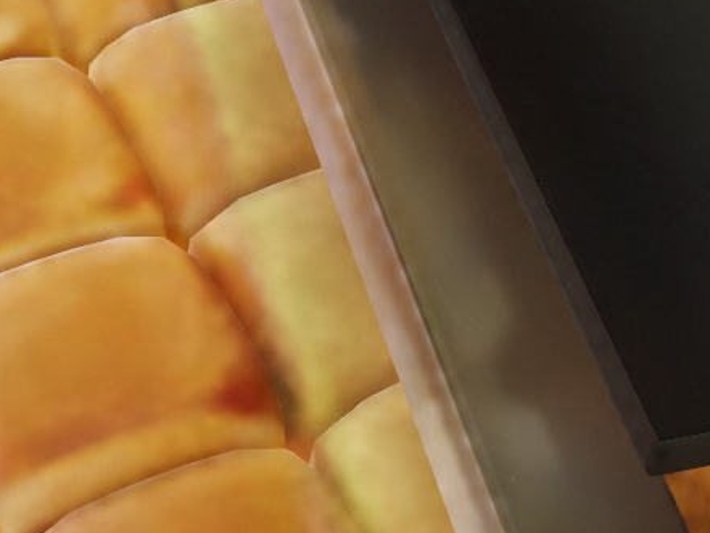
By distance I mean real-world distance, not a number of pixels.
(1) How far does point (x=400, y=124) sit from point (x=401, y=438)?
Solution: 6.2 inches
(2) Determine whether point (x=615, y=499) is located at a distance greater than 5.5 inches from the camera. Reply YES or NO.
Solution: YES
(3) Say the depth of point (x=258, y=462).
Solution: 19.1 inches
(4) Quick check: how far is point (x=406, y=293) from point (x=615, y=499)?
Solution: 2.3 inches
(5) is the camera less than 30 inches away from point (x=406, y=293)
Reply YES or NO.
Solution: YES
